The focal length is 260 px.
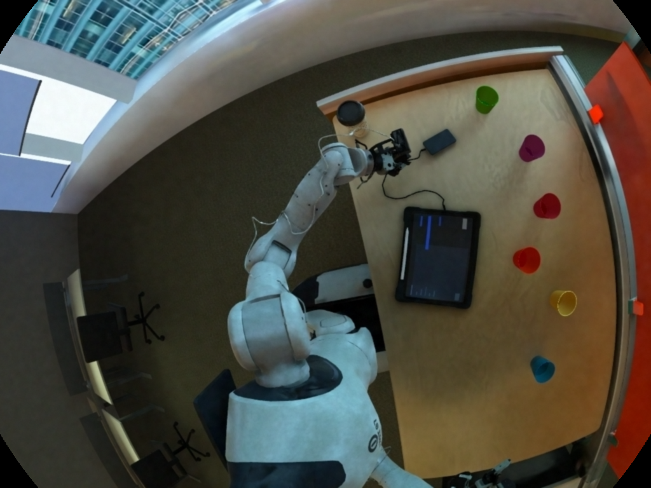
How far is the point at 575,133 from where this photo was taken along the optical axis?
1.866 feet

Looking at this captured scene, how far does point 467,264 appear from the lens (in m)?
0.729

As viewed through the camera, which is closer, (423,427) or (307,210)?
(307,210)

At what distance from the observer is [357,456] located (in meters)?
0.324

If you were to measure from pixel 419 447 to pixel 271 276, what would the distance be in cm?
92.6

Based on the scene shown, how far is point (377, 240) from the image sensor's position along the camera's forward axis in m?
0.850

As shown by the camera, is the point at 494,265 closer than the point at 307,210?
No

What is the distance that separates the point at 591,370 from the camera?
20.68 inches

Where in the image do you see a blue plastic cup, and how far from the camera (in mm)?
[543,370], 588 mm

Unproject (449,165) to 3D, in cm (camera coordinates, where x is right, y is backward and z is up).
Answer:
(40.8, -76.0, 25.8)

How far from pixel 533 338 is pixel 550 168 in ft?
1.905

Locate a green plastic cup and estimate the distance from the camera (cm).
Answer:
(482, 94), 67.3 cm

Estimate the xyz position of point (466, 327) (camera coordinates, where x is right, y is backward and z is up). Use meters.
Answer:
(0.465, -0.737, -0.275)

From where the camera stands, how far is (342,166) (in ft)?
2.057

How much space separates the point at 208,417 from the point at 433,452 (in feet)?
2.980

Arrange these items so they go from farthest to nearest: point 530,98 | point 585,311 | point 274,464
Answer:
point 530,98
point 585,311
point 274,464

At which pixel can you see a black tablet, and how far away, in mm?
[454, 241], 744 mm

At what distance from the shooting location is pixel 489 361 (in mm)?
700

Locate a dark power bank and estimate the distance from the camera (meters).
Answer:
[446,140], 0.747 meters

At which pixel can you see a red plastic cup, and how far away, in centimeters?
(530, 260), 64.3 centimeters

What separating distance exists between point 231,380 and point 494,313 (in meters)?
0.801

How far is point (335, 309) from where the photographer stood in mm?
1484

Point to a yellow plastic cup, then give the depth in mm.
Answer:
(561, 301), 606 mm
